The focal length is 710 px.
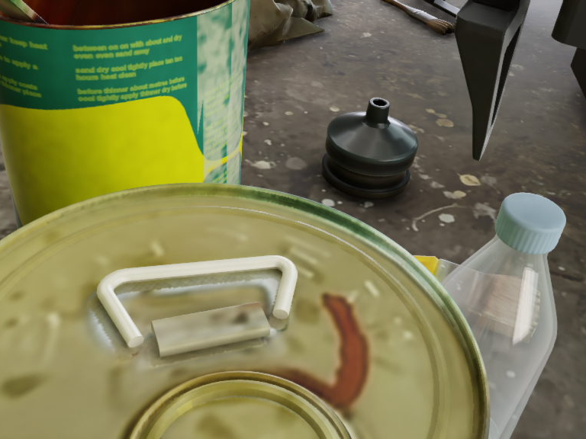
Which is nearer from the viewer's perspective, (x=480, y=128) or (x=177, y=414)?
(x=177, y=414)

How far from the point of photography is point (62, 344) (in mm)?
214

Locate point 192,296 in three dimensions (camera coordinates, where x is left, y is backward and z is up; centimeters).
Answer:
(3.3, -23.5, -2.5)

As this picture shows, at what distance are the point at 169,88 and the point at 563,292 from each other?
355 millimetres

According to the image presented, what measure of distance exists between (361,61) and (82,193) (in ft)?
1.712

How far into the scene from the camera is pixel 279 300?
0.232 meters

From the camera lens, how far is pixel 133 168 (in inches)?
16.69

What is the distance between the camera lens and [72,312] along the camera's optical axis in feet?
0.736

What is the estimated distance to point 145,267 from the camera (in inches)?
9.33

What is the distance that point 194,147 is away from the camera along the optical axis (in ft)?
1.449

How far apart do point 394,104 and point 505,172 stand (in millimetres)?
156

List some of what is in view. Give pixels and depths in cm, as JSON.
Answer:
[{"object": "small brush", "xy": [420, 14], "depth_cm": 98.8}]

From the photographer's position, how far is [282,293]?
0.234 metres

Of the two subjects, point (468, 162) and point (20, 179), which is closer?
point (20, 179)

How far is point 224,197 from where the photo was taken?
28.0 centimetres

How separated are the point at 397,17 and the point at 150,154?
26.24 inches

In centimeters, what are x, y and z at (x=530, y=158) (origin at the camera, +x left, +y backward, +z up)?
(-24.5, -72.9, 6.3)

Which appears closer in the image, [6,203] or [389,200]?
[6,203]
